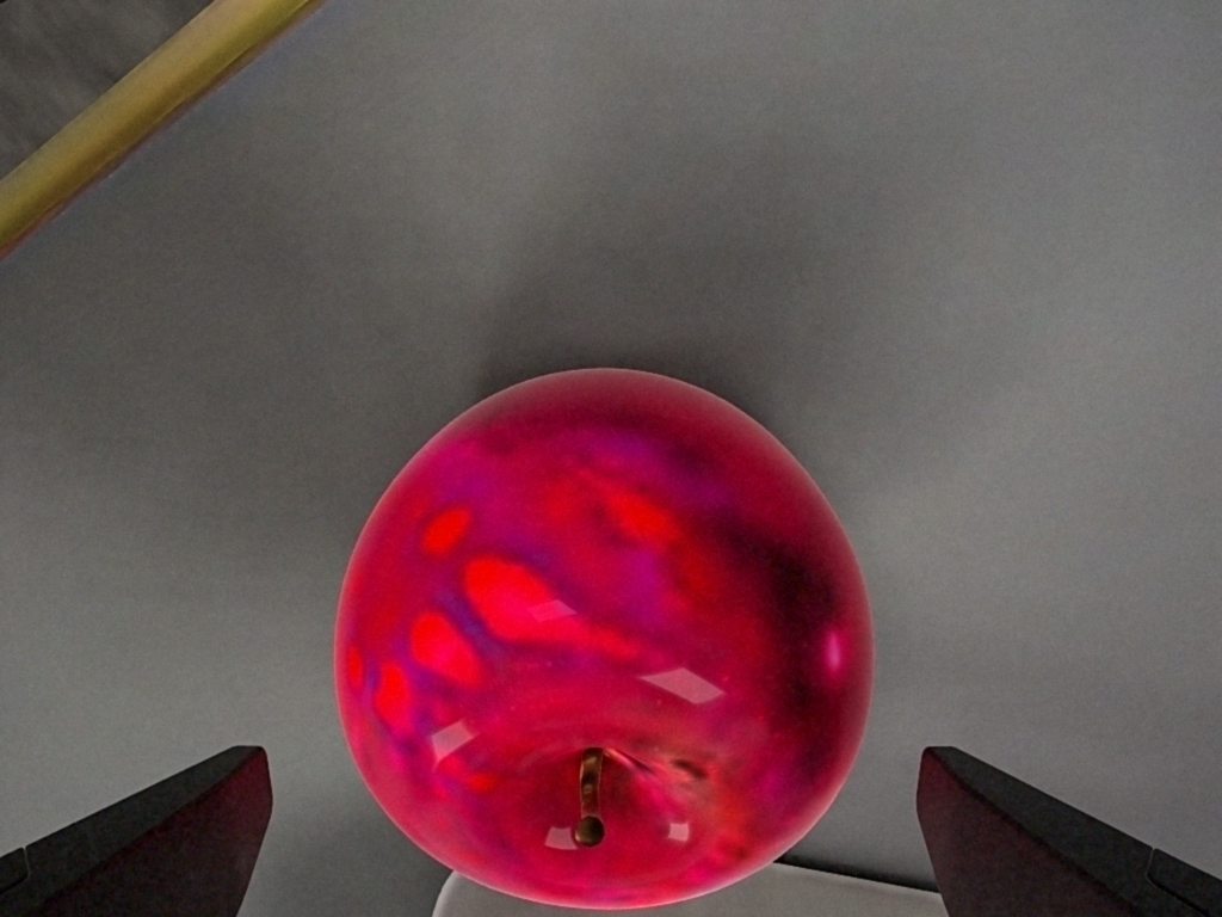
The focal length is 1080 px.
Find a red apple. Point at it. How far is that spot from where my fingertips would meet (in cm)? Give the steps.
Where the fingertips would meet: pixel (594, 768), depth ≈ 14.3 cm
Red apple: pixel (585, 605), depth ≈ 13.1 cm
Ahead = object depth − fingertip depth = 13.1 − 14.3 = -1.2 cm
Right of the fingertips ≈ -0.1 cm
Down from the fingertips ≈ -2.3 cm
Straight-line distance = √(ahead² + right² + down²) = √((-1.2)² + (-0.1)² + (-2.3)²) = 2.6 cm
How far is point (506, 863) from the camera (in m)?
0.15
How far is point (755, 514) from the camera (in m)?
0.14
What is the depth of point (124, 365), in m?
0.19
